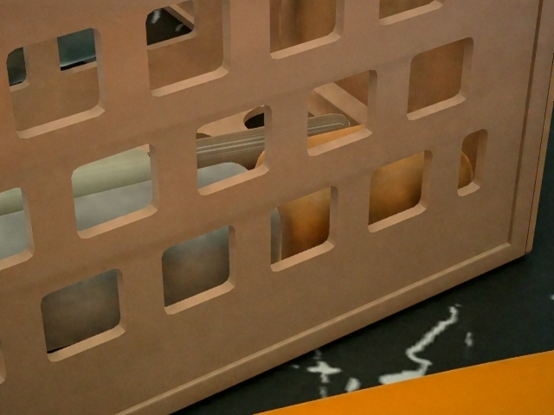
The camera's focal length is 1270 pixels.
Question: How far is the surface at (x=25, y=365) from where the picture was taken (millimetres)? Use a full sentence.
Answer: The camera's distance to the surface at (x=25, y=365) comes out to 193mm.

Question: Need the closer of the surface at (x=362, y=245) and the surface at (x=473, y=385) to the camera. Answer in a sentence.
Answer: In the depth comparison of the surface at (x=362, y=245) and the surface at (x=473, y=385), the closer one is the surface at (x=473, y=385).

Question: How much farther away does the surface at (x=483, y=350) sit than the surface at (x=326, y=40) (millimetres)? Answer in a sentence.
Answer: Relative to the camera, the surface at (x=483, y=350) is deeper than the surface at (x=326, y=40) by 36mm.

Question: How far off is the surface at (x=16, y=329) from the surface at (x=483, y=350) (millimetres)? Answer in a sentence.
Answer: As the crow flies, the surface at (x=483, y=350) to the surface at (x=16, y=329) is 89mm.

